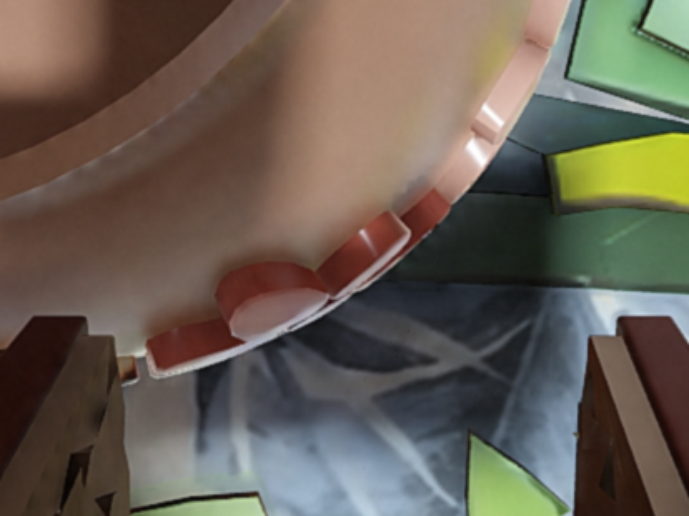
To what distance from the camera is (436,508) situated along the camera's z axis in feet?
0.980

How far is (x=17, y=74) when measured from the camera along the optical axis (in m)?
0.278

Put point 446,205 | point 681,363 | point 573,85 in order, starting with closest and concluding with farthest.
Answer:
point 681,363, point 446,205, point 573,85

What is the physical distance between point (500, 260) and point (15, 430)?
0.225 meters

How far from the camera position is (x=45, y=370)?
2.99 inches

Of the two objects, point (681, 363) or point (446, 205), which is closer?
point (681, 363)

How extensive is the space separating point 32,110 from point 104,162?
0.169 metres

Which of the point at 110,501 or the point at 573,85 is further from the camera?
the point at 573,85

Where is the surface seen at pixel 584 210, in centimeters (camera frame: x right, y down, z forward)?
(5.3, -1.0, 28.2)

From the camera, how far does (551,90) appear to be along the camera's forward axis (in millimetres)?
287

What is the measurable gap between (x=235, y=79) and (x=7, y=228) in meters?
0.026

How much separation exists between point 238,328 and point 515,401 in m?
0.154

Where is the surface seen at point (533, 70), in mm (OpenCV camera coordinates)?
(26, -25, 175)

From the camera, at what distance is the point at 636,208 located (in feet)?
0.943

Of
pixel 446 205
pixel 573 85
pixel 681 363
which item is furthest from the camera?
pixel 573 85

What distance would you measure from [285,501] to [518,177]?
0.299ft

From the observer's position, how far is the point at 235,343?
0.160 meters

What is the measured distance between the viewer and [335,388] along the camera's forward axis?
29.4 cm

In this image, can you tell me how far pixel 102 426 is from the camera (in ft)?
0.252

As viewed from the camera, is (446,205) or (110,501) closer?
(110,501)

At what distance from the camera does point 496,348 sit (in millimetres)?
294

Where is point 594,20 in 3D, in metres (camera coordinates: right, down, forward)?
(0.055, -0.052, 0.280)
